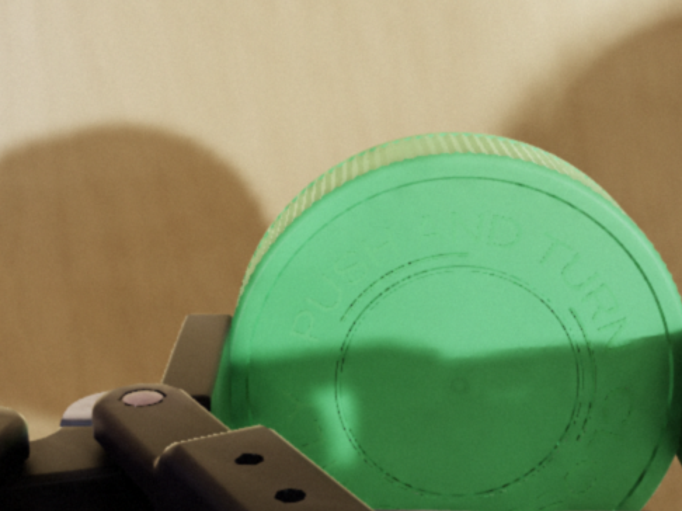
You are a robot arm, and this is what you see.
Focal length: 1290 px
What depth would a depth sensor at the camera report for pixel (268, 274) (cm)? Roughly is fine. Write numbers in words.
nineteen centimetres
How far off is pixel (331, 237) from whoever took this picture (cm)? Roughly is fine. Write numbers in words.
nineteen centimetres
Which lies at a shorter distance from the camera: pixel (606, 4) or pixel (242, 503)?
pixel (242, 503)
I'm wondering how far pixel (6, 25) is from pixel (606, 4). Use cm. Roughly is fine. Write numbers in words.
fourteen centimetres
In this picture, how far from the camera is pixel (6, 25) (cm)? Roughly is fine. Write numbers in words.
thirty centimetres
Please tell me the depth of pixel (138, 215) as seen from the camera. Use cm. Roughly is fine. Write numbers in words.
thirty-one centimetres
